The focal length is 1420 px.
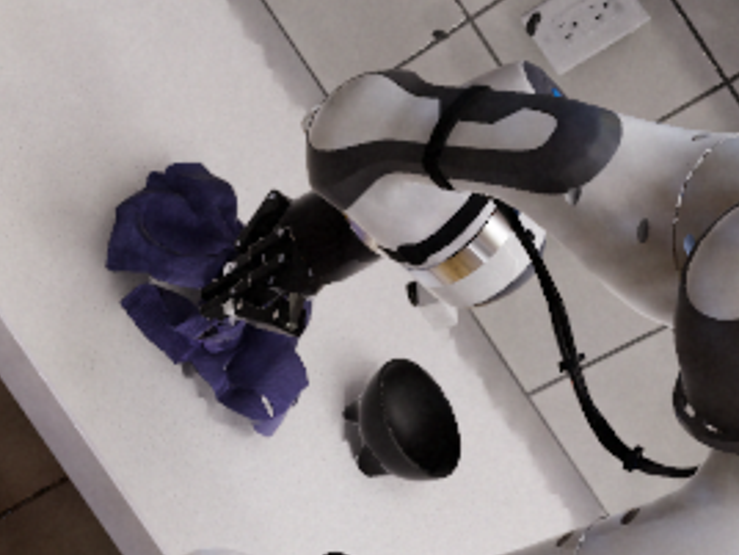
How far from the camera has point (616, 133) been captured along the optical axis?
75.6 centimetres

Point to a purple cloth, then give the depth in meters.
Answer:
[166, 238], 1.269 meters

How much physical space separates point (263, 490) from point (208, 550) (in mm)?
556

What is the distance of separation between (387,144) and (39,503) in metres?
0.518

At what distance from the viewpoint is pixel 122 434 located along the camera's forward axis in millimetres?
1149

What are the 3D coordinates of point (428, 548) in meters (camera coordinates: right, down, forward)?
(0.058, 0.258, 1.403)

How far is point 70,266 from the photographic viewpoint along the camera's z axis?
3.888ft

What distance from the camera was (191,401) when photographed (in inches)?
48.39

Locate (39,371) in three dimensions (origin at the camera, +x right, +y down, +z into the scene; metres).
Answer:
(-0.253, 0.071, 1.110)

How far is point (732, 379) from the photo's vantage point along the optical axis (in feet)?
1.821

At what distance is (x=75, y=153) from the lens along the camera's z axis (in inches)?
49.28

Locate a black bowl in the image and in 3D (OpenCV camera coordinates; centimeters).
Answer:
[412, 421], at (4.3, 14.1, 143.1)

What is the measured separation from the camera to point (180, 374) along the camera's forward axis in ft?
4.047

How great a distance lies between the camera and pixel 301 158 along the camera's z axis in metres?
1.536
